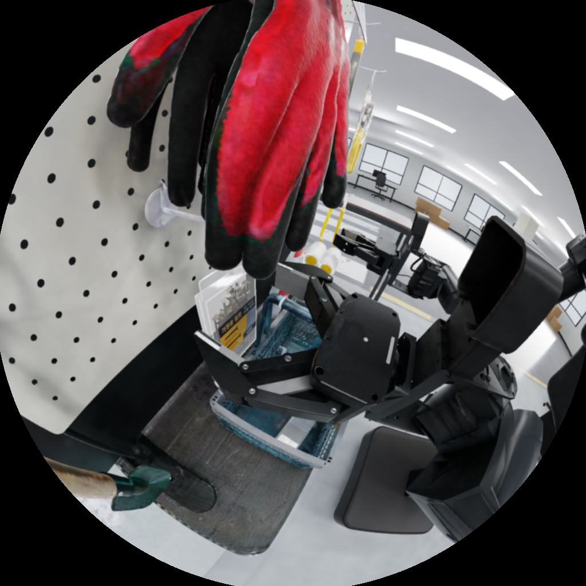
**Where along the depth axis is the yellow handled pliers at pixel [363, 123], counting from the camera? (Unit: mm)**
~275 mm

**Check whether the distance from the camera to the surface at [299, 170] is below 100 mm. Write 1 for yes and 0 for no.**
1

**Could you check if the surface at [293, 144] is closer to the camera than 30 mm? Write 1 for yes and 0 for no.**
0

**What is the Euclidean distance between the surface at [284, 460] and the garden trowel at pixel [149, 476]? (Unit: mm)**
~288 mm

